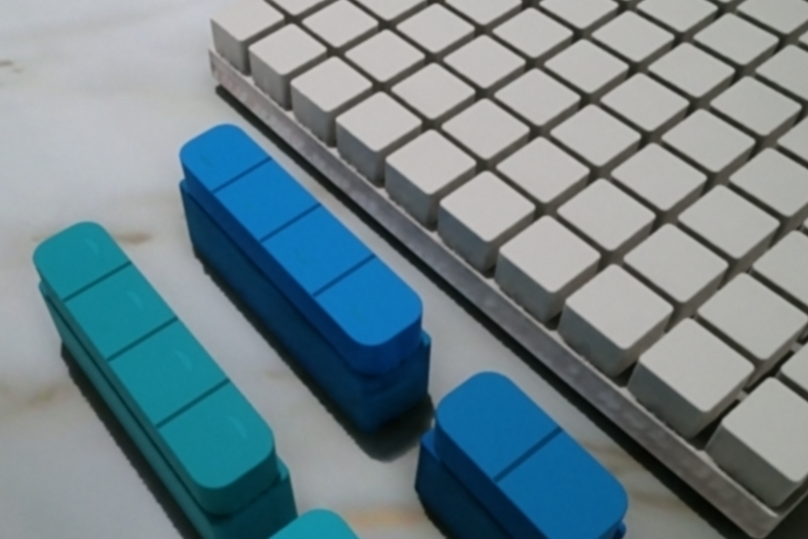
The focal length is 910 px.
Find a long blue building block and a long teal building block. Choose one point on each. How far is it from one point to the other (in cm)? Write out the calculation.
Long blue building block: pixel (303, 265), depth ~ 32.5 cm
Long teal building block: pixel (129, 353), depth ~ 30.7 cm
Difference in the image plane ~ 6.7 cm
Depth difference = 32.5 - 30.7 = 1.8 cm
Distance = sqrt(difference in the image plane**2 + depth difference**2) = sqrt(6.7**2 + 1.8**2) = 6.9 cm
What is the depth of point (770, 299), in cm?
31.8
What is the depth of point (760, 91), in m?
0.39
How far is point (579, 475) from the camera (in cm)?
26.9
